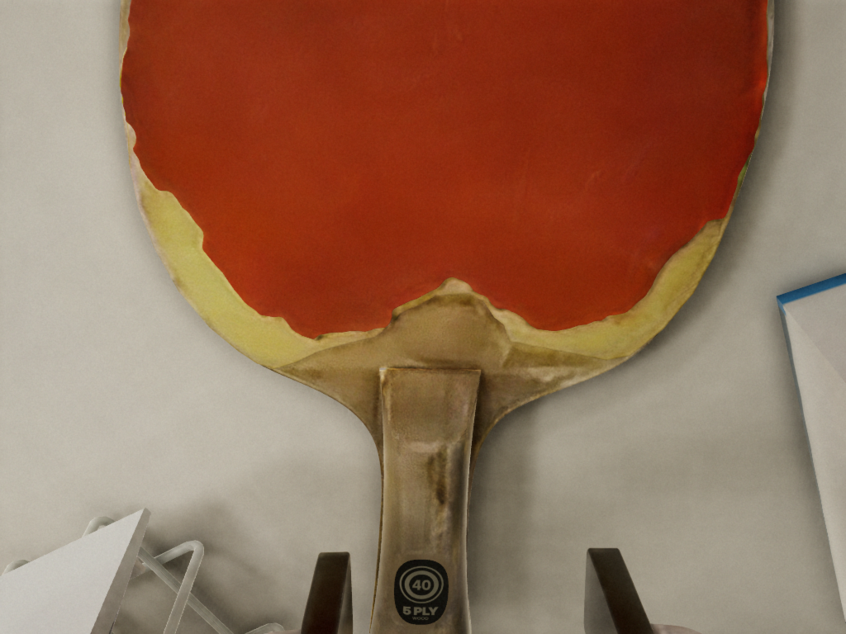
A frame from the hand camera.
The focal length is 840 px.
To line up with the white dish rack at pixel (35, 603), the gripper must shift left.
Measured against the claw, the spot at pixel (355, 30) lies left.
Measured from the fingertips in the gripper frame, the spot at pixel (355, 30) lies 2.5 centimetres to the left, 12.4 centimetres up and 2.1 centimetres forward.
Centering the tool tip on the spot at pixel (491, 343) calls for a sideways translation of 0.8 centimetres to the right.
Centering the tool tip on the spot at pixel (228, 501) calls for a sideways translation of 7.2 centimetres to the left.
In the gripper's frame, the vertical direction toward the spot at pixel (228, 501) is down.
